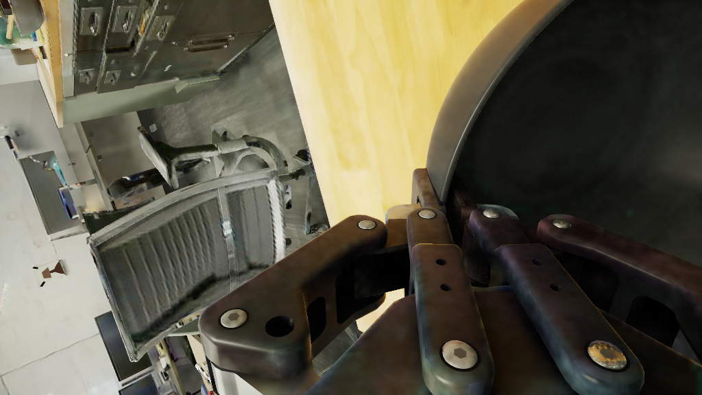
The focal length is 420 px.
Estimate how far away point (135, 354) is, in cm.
140.6
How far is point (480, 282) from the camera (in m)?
0.130
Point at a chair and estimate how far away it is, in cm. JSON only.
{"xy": [146, 247], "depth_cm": 128.5}
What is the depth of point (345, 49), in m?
0.510
